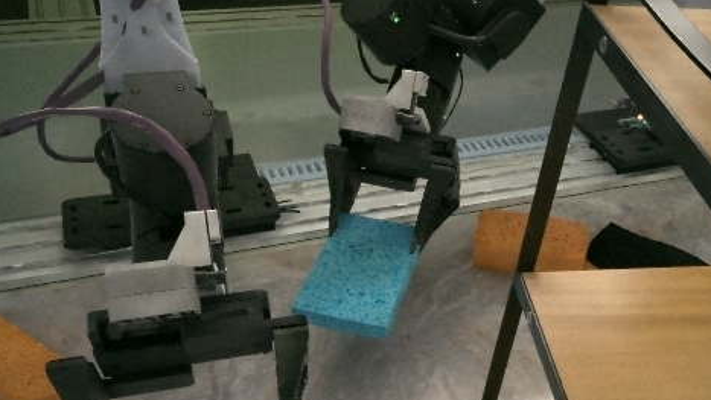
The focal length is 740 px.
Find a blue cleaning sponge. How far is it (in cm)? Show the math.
Location: (375, 251)
Opposite edges: (318, 258), (404, 291)
Size in the image = √((404 − 318)² + (291 − 258)²) = 92 px
True size ≈ 7.8 cm
Depth = focal length × true size ÷ size in the image = 740 × 7.8 ÷ 92 = 62.7 cm
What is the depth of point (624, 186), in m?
0.915
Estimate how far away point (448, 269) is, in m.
0.730
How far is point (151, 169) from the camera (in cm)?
41.1
